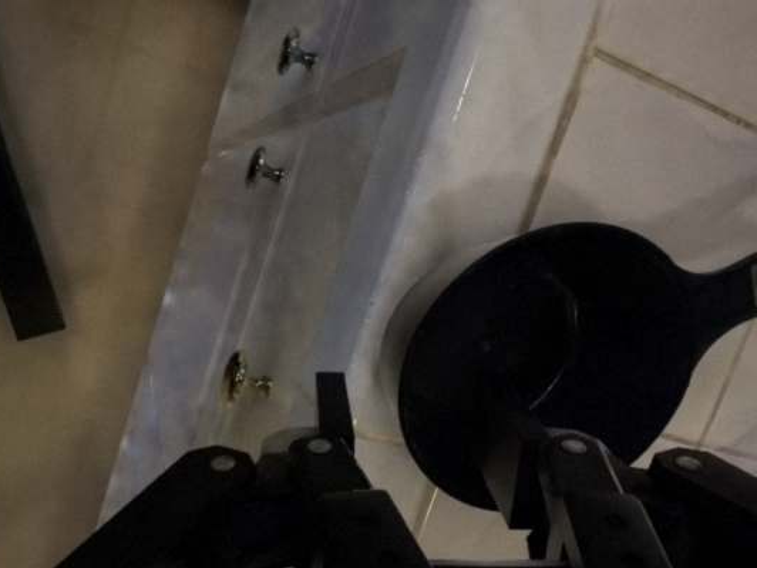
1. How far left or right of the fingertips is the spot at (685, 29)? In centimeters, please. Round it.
right: 10
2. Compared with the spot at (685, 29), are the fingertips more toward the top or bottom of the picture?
bottom
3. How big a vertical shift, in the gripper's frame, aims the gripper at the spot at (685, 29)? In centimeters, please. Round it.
up: 9
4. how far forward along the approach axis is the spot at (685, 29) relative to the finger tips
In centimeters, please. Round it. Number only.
8
